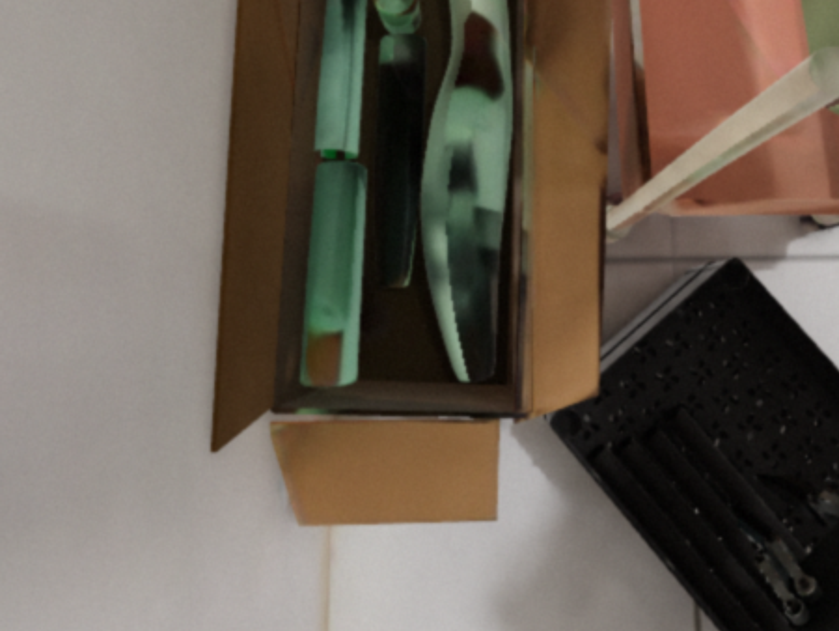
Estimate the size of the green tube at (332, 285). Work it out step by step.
Physical size ≈ 15.2 cm
Edge pixels: (328, 386), (339, 160)
Size in pixels = √((339 − 328)² + (386 − 160)²) = 226 px
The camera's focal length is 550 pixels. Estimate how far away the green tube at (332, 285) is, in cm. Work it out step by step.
Distance = focal length × physical size / size in pixels = 550 × 15.2 / 226 = 37.0 cm
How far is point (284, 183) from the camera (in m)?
0.336
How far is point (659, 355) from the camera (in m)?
0.448
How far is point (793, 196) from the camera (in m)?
0.447
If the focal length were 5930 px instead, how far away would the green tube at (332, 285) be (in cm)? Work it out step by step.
Distance = focal length × physical size / size in pixels = 5930 × 15.2 / 226 = 398.8 cm
